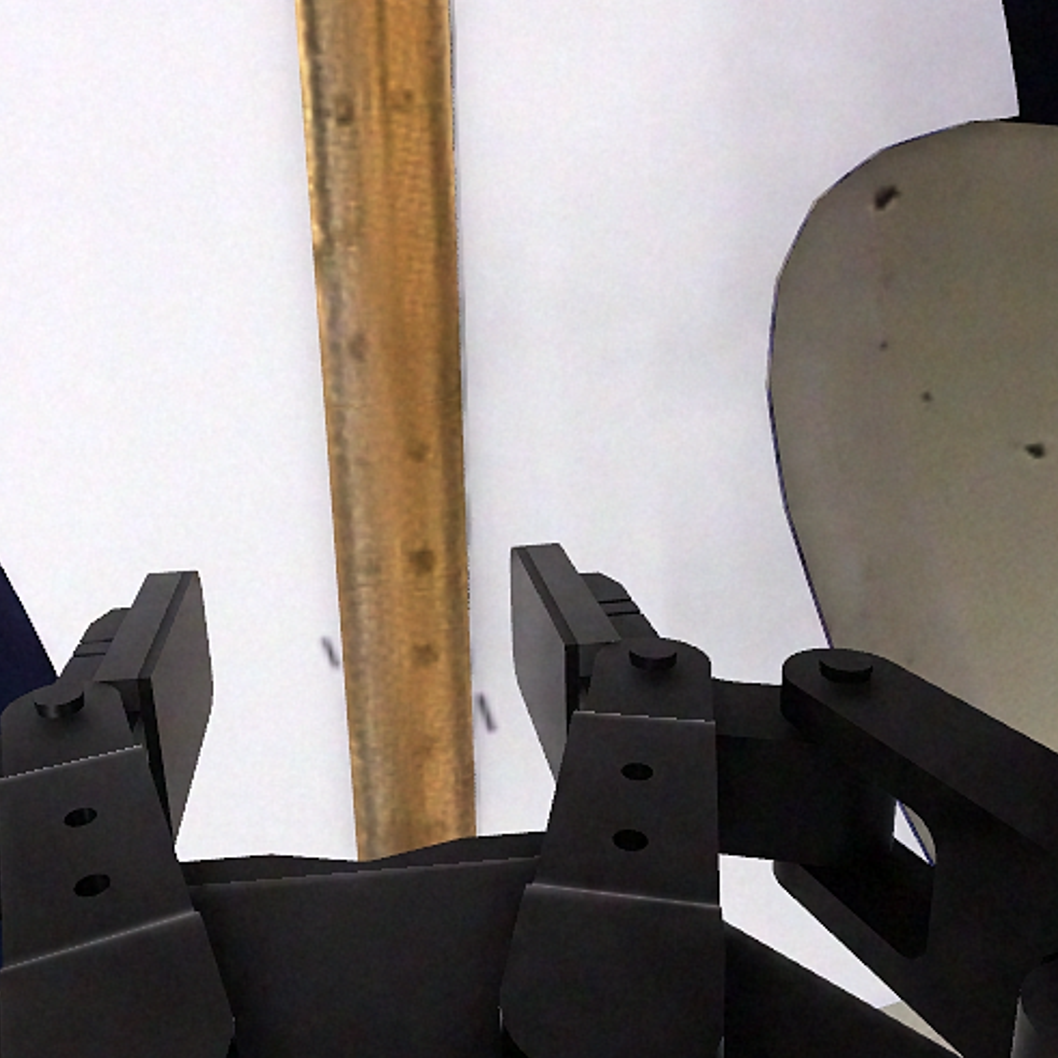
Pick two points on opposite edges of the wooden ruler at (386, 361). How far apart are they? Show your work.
True size ≈ 3.1 cm
Edges: (321, 366), (460, 356)
Size in pixels = √((460 − 321)² + (366 − 356)²) = 139 px
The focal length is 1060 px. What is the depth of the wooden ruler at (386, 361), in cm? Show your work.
Depth = focal length × true size ÷ size in pixels = 1060 × 3.1 ÷ 139 = 23.6 cm
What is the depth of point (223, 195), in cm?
22.5
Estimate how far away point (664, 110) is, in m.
0.22
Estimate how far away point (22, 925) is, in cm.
7.0
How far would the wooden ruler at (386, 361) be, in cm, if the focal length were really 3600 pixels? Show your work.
Depth = focal length × true size ÷ size in pixels = 3600 × 3.1 ÷ 139 = 80.3 cm
